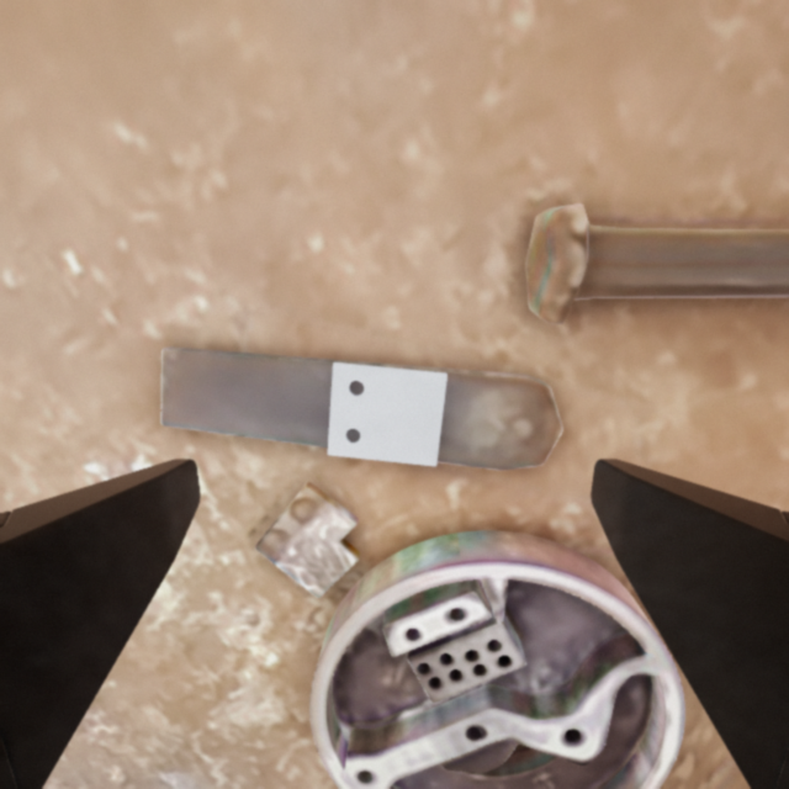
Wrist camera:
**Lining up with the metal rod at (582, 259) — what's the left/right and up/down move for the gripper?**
Jog 2.1 in to the right and 1.9 in up.

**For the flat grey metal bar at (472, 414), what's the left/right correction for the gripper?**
Maybe 1.2 in to the right.

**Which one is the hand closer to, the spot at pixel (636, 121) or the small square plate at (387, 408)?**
The small square plate at (387, 408) sits closer.

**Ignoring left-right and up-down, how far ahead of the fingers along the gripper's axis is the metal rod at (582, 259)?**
1.7 in along the approach axis.

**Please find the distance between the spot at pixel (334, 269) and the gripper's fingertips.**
Close to 3.8 in.

